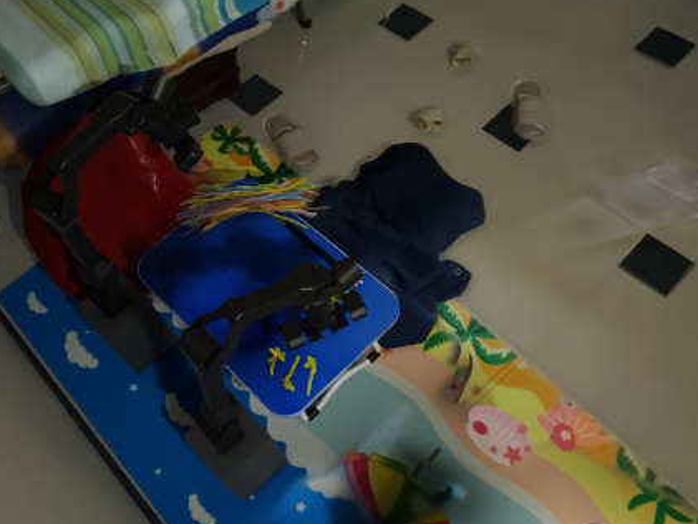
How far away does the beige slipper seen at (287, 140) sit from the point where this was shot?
around 7.0 ft
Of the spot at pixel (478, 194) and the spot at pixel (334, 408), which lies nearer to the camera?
the spot at pixel (334, 408)
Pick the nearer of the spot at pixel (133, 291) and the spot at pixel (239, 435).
the spot at pixel (239, 435)
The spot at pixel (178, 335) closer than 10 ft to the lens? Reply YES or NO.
YES
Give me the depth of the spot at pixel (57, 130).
around 6.1 ft
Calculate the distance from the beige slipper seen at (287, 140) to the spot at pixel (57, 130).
around 2.2 ft
